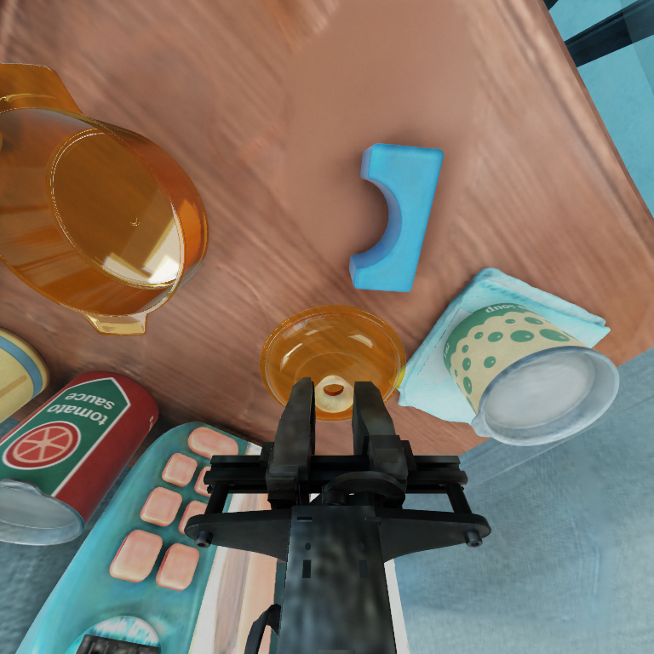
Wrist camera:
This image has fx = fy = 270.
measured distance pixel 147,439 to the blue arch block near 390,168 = 278 mm
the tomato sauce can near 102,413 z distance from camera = 178 mm
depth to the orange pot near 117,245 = 158 mm
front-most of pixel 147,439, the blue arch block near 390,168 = the blue arch block near 390,168
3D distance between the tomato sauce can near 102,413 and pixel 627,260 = 345 mm
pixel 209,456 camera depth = 195 mm
